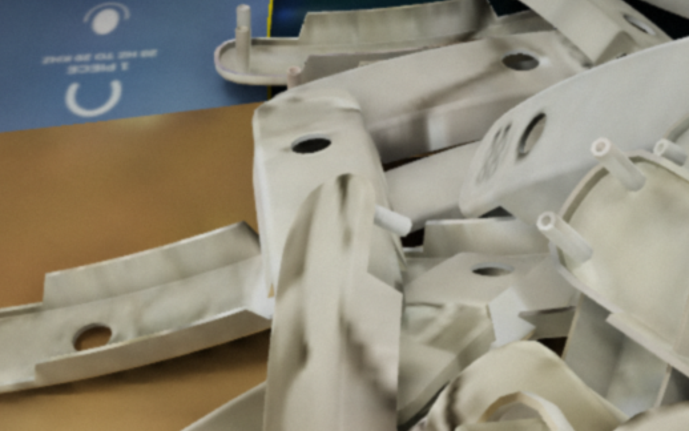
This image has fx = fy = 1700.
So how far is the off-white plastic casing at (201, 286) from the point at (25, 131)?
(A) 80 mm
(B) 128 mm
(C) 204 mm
(A)
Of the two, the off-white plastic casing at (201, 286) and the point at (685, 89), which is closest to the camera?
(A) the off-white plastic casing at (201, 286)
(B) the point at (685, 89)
(B)
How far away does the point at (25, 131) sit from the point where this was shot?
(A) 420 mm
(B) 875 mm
(A)
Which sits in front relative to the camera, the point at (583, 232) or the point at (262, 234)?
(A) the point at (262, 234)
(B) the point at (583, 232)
(B)
